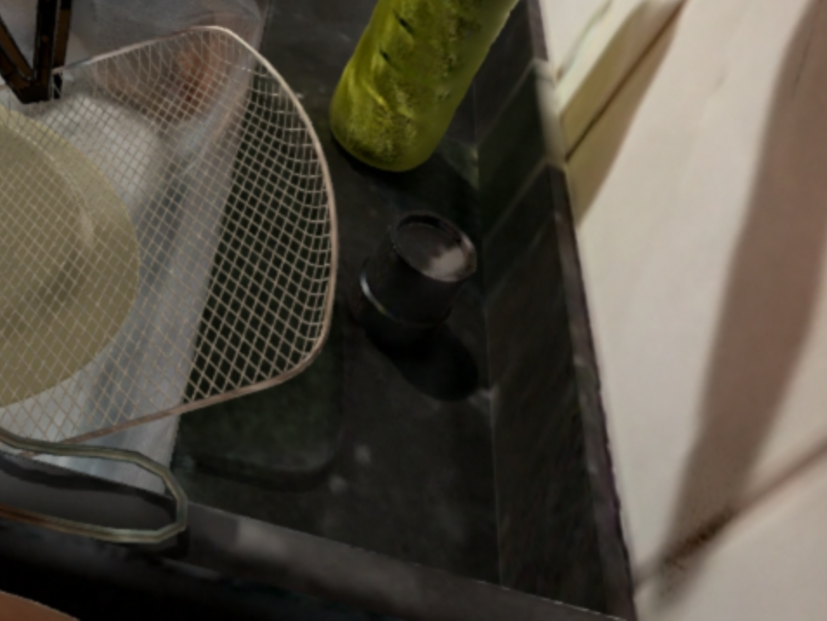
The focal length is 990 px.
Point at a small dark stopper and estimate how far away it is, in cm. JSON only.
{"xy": [432, 247], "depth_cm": 40.4}
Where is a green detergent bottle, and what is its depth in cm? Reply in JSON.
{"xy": [387, 89], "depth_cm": 45.5}
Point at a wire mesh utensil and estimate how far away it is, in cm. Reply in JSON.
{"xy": [236, 39], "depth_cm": 50.1}
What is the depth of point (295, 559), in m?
0.21
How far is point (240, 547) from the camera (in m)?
0.21
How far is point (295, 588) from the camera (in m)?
0.21
